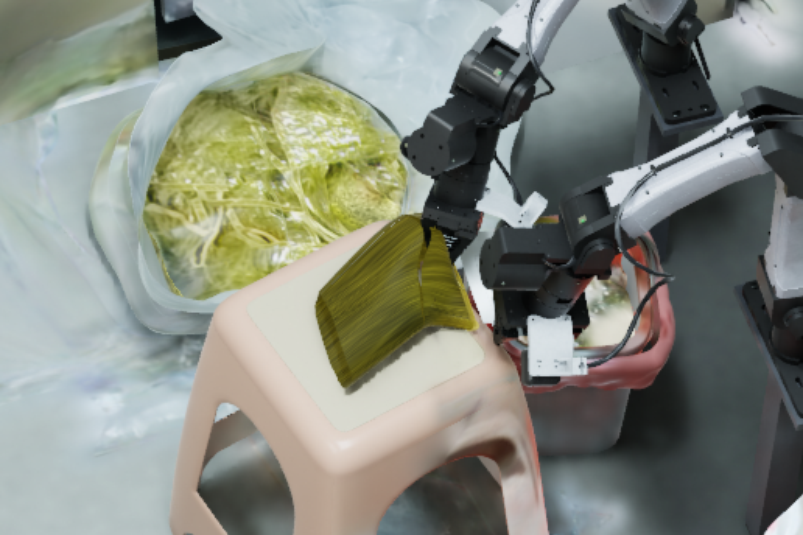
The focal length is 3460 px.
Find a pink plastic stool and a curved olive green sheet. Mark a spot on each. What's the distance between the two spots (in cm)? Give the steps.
Pink plastic stool: at (458, 378), depth ≈ 394.9 cm
Curved olive green sheet: at (385, 266), depth ≈ 396.3 cm
Gap in the image plane ≈ 15.3 cm
Depth gap = 396.3 - 394.9 = 1.4 cm
Straight-line distance = √(gap in the image plane² + depth gap²) = √(15.3² + 1.4²) = 15.4 cm
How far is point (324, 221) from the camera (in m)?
4.580
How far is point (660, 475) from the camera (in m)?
4.452
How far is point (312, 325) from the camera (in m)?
3.982
